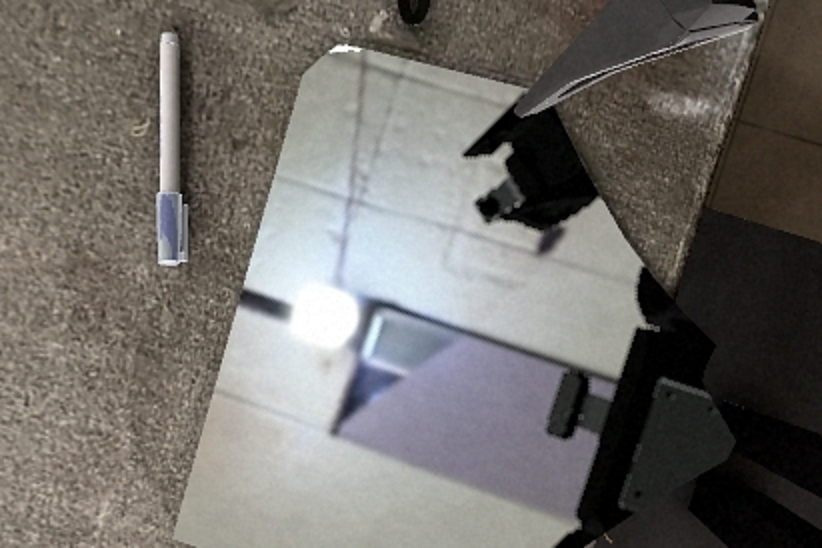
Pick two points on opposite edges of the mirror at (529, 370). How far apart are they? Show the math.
Actual size ≈ 28.1 cm
Endpoints: (242, 290), (727, 426)
Size in pixels = √((727 − 242)² + (426 − 290)²) = 504 px
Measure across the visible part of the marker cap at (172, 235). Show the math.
Actual size ≈ 4.1 cm
Endpoints: (172, 192), (172, 264)
Size in pixels = 264 − 192 = 72 px
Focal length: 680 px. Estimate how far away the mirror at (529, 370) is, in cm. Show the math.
Depth = focal length × actual size / size in pixels = 680 × 28.1 / 504 = 37.9 cm
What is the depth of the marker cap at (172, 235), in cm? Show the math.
Depth = focal length × actual size / size in pixels = 680 × 4.1 / 72 = 38.7 cm
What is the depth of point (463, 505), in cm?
37.7
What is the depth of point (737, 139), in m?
1.12
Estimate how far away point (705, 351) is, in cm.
37.0
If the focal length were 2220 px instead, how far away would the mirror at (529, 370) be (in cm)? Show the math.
Depth = focal length × actual size / size in pixels = 2220 × 28.1 / 504 = 123.8 cm
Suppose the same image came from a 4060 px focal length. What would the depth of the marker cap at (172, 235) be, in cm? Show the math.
Depth = focal length × actual size / size in pixels = 4060 × 4.1 / 72 = 231.2 cm
